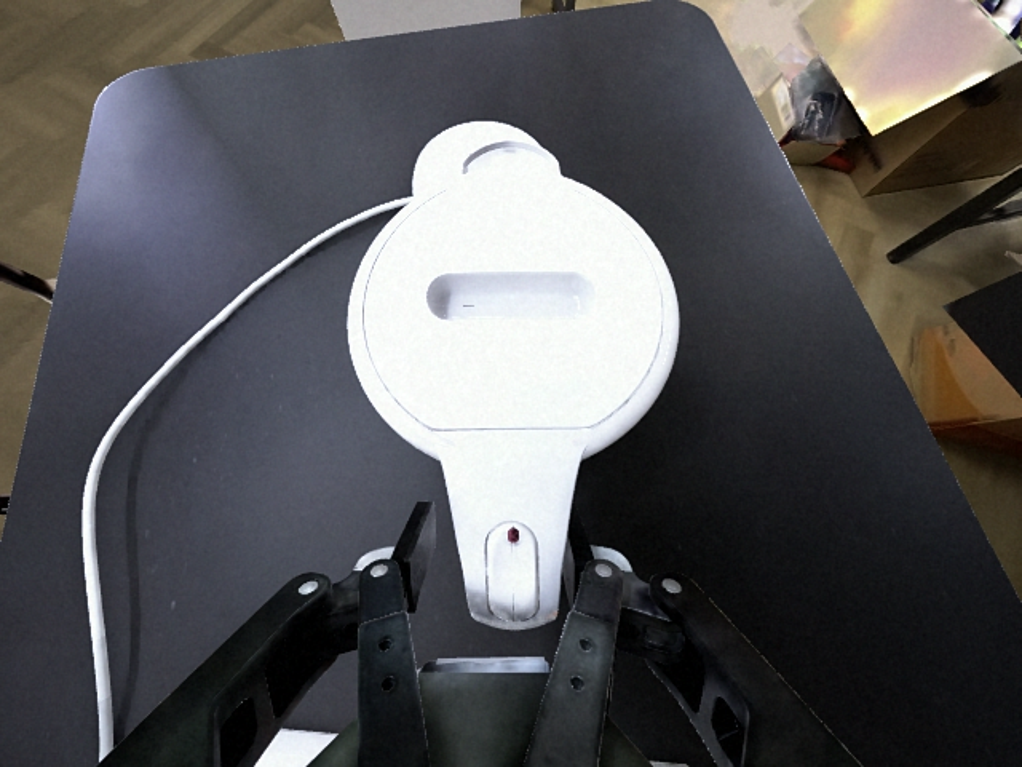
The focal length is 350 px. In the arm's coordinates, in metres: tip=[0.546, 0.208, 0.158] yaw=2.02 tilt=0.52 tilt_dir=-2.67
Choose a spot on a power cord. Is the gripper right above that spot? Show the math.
Power cord: at (106, 747)
Spot straight below the gripper: (501, 509)
Offset right in the image ~ -0.242 m
Offset up in the image ~ -0.139 m
Image right, in the arm's axes = (cos(yaw), sin(yaw)) = (cos(2.02), sin(2.02)) = (-0.434, 0.901)
Image up, in the arm's axes = (-sin(yaw), cos(yaw)) = (-0.901, -0.434)
Move = offset right * image right + offset up * image up = -0.242 * (-0.434, 0.901) + (-0.139) * (-0.901, -0.434) = (0.230, -0.158) m
Goal = tip + move = (0.546, 0.208) + (0.230, -0.158) = (0.776, 0.050) m
Length of the move = sqrt(0.230**2 + (-0.158)**2) = 0.279 m
Lined up (within 0.02 m)? 0.279 >= 0.02, so no
